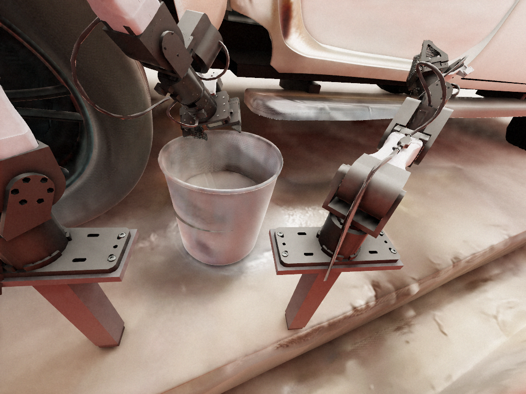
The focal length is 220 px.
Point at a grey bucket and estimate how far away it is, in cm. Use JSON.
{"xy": [243, 175], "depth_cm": 74.2}
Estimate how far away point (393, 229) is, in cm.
89.2
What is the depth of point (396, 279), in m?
0.71
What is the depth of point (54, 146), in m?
0.62
